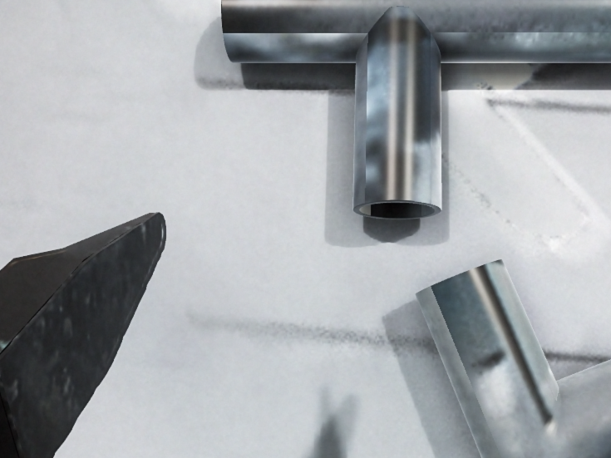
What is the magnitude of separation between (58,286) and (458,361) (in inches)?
5.73

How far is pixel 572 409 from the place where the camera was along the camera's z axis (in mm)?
196

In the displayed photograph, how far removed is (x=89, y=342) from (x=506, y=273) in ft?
0.493

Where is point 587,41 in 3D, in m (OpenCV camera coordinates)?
(0.102, -0.068, 0.223)

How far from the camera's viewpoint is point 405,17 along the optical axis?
224 millimetres

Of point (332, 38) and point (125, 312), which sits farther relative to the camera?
point (332, 38)

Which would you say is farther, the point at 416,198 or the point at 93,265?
the point at 416,198

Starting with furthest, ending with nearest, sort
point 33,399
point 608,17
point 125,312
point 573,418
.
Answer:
point 608,17, point 573,418, point 125,312, point 33,399

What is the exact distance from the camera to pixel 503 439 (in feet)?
0.644

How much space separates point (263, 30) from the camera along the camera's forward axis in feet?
0.765

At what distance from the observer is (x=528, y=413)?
194 millimetres

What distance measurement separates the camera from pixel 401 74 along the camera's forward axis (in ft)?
0.722

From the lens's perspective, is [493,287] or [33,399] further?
[493,287]

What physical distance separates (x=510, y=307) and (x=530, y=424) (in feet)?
0.120

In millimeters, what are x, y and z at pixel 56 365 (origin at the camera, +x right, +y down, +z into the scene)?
(-35, 19, 91)

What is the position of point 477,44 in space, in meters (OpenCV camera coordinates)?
(0.063, -0.067, 0.228)

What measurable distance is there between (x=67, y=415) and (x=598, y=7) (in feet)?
0.698

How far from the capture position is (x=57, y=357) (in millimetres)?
91

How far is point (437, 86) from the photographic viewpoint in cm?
22.7

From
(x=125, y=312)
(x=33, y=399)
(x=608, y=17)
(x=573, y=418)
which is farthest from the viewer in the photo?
(x=608, y=17)

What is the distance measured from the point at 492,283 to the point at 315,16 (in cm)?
11.4

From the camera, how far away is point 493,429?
19.8 cm

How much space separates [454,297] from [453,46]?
0.305 ft
